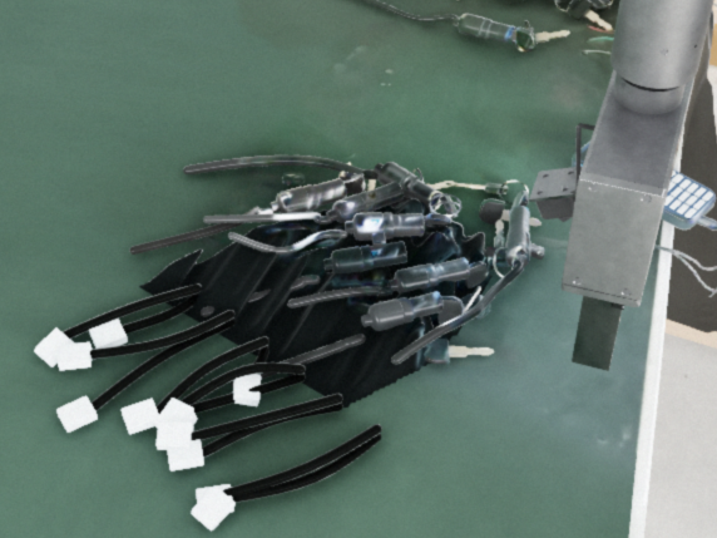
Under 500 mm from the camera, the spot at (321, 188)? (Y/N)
N
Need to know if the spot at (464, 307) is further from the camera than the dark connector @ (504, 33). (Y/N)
N
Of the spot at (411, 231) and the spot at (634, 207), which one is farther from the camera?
spot at (411, 231)
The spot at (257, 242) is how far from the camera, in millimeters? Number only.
1027
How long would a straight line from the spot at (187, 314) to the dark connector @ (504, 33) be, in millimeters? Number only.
449
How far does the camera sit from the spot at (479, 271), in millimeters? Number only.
1036
